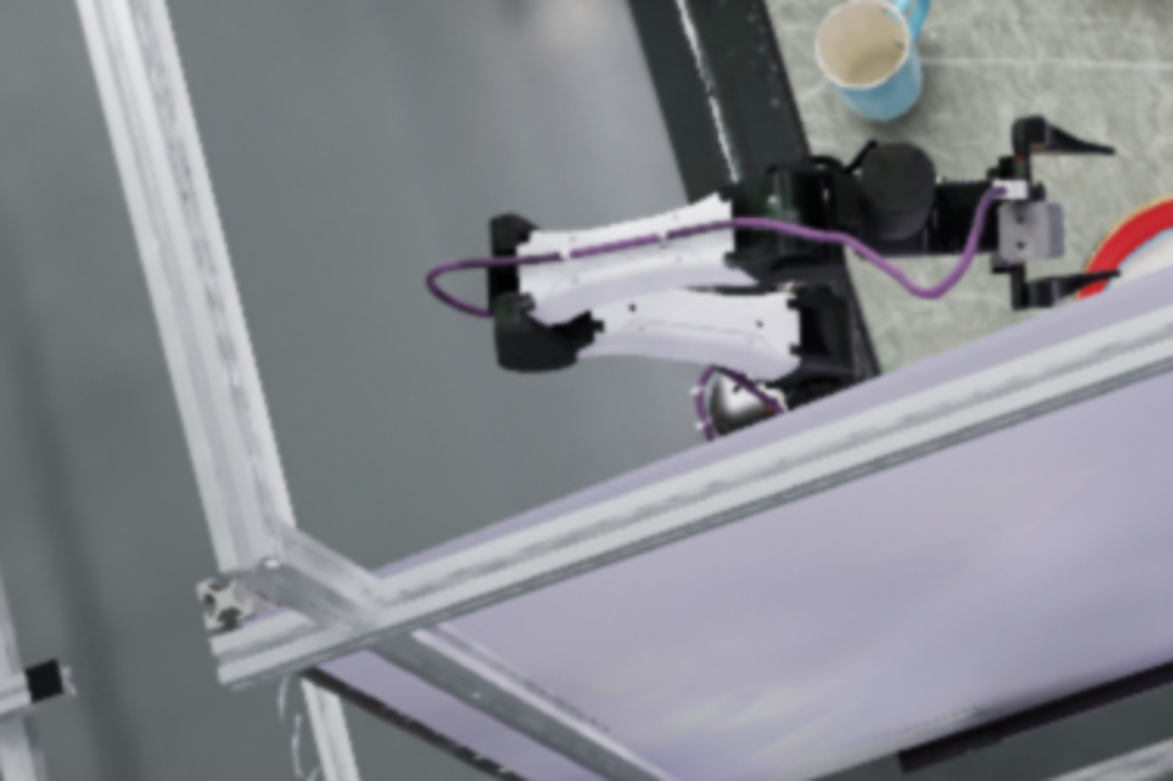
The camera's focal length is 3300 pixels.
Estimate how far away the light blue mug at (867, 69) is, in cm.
289.8
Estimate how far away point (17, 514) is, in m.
3.84
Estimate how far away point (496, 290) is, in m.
2.55
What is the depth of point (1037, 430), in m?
2.14
